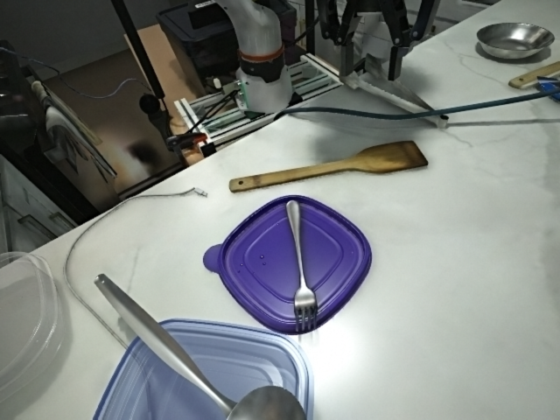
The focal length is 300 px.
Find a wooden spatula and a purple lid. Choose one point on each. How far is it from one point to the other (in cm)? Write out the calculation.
Wooden spatula: pixel (387, 156), depth ≈ 45.5 cm
Purple lid: pixel (262, 237), depth ≈ 39.3 cm
Gap across the image ≈ 22.1 cm
Depth gap = 45.5 - 39.3 = 6.2 cm
Distance = sqrt(gap across the image^2 + depth gap^2) = sqrt(22.1^2 + 6.2^2) = 23.0 cm
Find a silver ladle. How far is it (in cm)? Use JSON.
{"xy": [254, 407], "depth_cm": 20.8}
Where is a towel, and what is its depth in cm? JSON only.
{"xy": [59, 119], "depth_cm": 92.8}
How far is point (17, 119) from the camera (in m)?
0.743
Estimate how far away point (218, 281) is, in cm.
36.2
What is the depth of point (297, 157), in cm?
48.7
